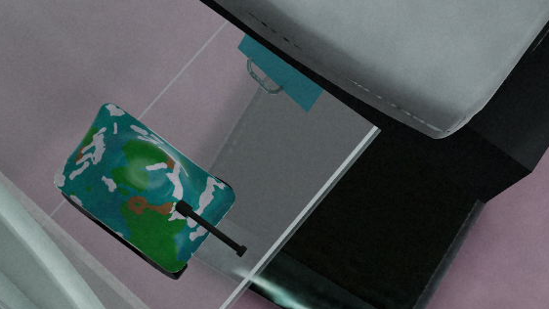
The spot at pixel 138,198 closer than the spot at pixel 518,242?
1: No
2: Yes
2
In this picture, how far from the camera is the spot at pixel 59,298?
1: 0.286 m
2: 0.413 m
2
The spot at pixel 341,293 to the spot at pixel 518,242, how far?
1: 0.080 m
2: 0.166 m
1
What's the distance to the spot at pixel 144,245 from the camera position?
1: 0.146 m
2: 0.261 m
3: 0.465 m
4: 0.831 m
3
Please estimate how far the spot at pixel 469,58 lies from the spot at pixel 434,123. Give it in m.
0.012 m
